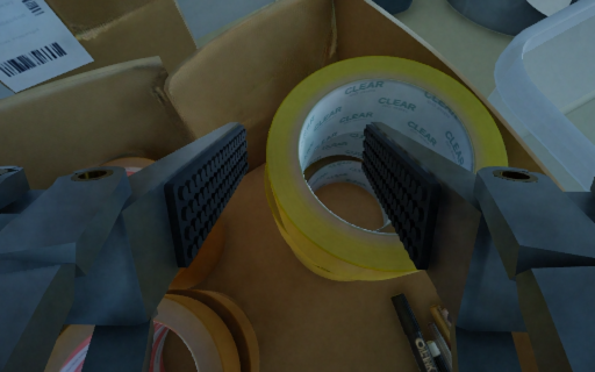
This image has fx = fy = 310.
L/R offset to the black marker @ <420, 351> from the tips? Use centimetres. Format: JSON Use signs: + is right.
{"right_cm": 10.0}

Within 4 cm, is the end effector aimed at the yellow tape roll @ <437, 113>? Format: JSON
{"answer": false}

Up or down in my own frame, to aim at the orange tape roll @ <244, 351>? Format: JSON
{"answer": "down"}

